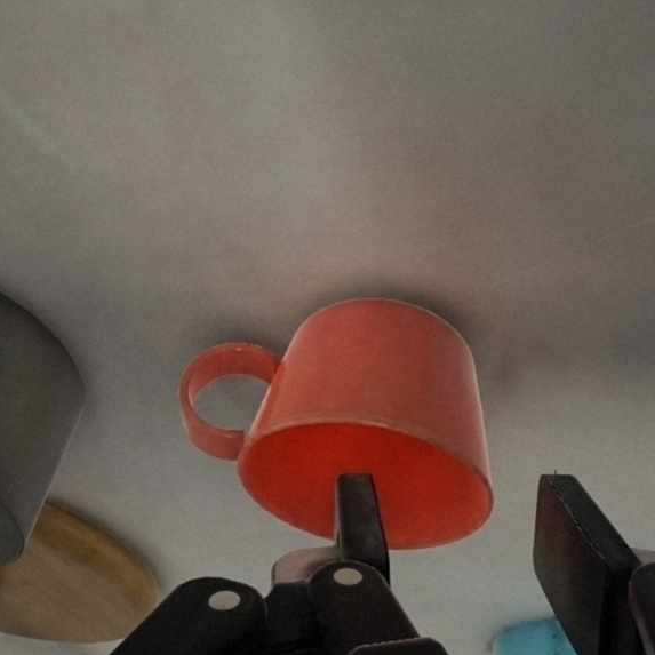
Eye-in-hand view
The distance from the camera to the spot at (x=440, y=536) is 8.0 inches.
Between the spot at (x=368, y=561) and the orange cup at (x=341, y=374), the greater distance from the camera belongs to the orange cup at (x=341, y=374).
The photo places the spot at (x=560, y=592) at a depth of 6.0 inches.
Measured point to point, the orange cup at (x=341, y=374) and the spot at (x=350, y=576) are 2.4 inches apart.
